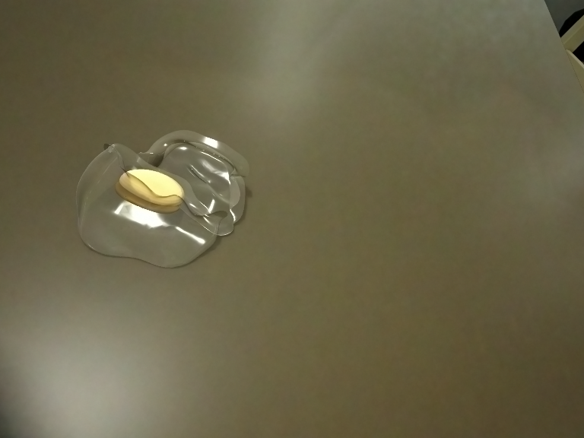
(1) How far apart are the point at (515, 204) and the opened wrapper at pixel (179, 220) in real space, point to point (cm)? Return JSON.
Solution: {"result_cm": 20.7}
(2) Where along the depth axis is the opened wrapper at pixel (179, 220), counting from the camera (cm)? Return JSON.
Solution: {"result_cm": 14.1}
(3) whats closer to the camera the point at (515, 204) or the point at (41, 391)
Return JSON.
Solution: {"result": "point at (41, 391)"}
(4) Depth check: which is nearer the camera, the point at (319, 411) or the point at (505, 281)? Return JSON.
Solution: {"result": "point at (319, 411)"}
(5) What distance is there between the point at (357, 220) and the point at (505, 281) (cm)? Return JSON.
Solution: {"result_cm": 8.5}
